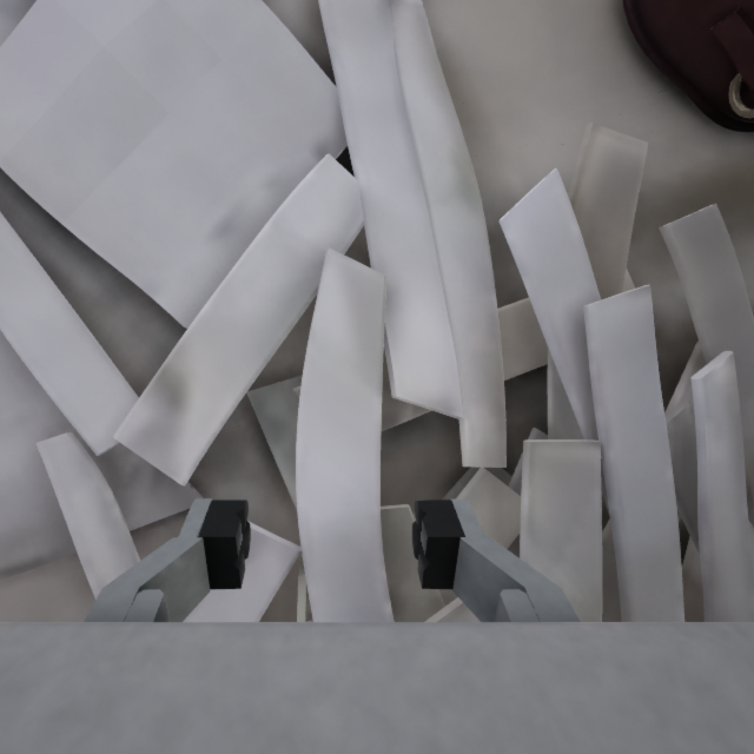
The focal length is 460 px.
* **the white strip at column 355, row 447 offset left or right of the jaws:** right by 0.3 in
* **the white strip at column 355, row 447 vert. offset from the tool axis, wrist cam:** up by 0.2 in
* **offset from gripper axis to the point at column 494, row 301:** right by 2.5 in, then up by 1.9 in
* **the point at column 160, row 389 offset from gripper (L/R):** left by 2.5 in
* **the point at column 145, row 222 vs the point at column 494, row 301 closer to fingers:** the point at column 494, row 301
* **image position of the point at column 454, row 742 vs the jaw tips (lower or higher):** lower
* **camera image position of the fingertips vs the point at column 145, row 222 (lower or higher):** lower
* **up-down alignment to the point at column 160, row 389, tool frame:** up by 0.7 in
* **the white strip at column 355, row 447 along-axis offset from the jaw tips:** 1.1 in
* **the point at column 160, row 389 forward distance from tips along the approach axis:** 1.9 in
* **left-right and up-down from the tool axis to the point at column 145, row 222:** left by 3.0 in, then up by 2.9 in
